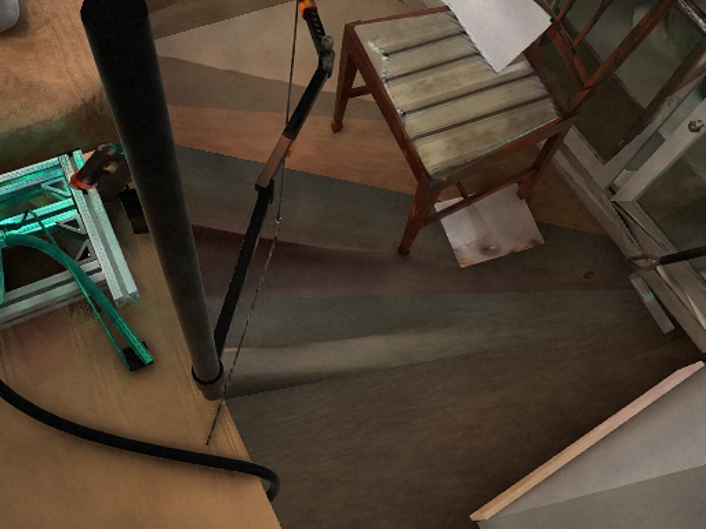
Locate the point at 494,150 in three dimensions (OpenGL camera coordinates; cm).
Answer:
(33.8, 27.2, -171.5)

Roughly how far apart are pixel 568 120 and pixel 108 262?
1192 mm

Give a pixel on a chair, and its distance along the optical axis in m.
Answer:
(481, 130), 1.726 m

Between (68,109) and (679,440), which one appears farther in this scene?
(68,109)

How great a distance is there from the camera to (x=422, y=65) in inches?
70.32

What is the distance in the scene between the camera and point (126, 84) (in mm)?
400

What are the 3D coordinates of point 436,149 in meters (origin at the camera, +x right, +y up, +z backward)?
(0.196, 0.270, -1.686)

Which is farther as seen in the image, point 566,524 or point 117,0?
point 566,524

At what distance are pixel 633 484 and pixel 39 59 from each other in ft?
3.933

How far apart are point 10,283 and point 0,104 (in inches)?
13.05

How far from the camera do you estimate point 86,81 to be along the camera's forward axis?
1255mm

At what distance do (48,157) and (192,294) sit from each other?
2.474ft

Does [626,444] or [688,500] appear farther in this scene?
[626,444]

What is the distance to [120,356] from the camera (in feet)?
3.578

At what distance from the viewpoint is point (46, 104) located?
1.229 meters

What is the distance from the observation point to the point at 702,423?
1.156 metres

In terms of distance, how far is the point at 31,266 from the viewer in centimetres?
112.1

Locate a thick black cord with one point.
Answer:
(156, 448)

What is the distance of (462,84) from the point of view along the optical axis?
5.826 ft
